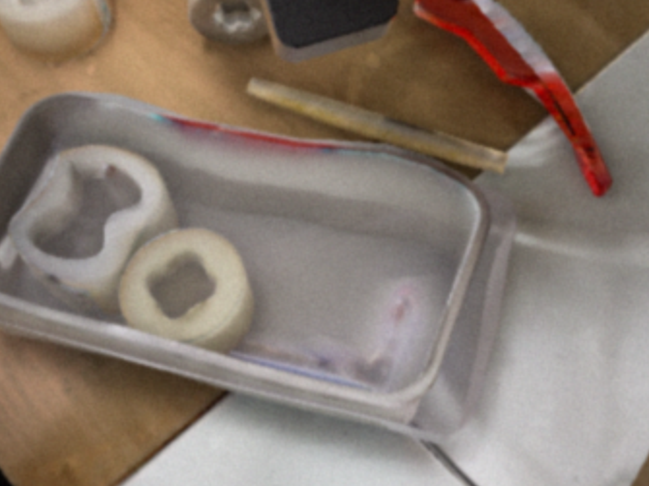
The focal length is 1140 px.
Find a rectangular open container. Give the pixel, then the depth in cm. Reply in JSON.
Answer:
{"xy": [394, 303], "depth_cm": 56.6}

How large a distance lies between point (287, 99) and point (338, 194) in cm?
9.3

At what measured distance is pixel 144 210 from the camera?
59.4 cm

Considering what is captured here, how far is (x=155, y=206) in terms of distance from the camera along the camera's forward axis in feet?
1.950

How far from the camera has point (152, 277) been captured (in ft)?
1.911

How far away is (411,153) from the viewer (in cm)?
56.3

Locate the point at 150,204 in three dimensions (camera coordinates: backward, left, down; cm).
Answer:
(-59.5, 9.2, -2.0)

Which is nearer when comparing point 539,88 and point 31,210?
point 31,210

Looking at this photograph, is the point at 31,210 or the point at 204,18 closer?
the point at 31,210

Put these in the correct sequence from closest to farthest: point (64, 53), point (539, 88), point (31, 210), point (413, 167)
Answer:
point (413, 167)
point (31, 210)
point (539, 88)
point (64, 53)

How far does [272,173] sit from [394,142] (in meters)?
0.087

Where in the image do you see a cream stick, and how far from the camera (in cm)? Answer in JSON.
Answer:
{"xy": [320, 105], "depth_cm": 65.5}

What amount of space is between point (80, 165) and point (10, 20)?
119 mm

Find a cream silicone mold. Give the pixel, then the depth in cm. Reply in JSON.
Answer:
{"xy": [221, 308], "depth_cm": 56.4}

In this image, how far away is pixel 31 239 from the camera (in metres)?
0.599

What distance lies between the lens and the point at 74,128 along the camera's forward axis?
0.622 meters

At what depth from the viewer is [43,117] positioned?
23.89 inches

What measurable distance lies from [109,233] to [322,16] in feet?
0.727

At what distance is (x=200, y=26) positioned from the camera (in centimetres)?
67.9

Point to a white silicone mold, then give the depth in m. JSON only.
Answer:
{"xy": [24, 237], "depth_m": 0.592}

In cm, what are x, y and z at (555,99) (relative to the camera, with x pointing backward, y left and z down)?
(-64.6, -12.8, -8.0)
